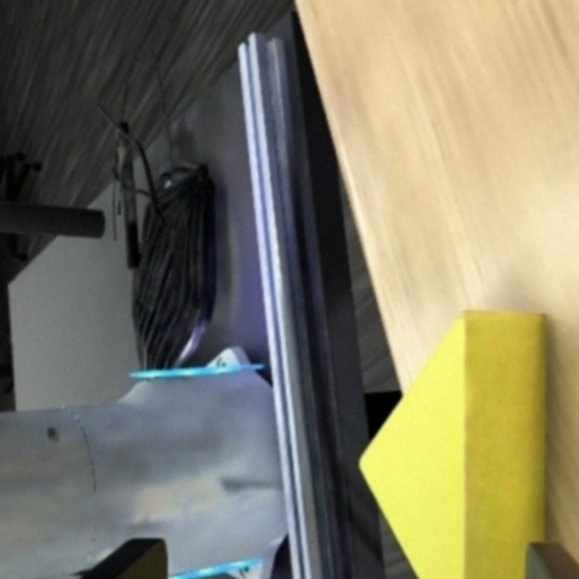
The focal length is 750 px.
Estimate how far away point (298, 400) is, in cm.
51.8
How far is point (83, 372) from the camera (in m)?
0.952
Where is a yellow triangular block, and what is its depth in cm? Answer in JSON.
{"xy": [455, 515], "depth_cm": 22.5}
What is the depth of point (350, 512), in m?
0.519
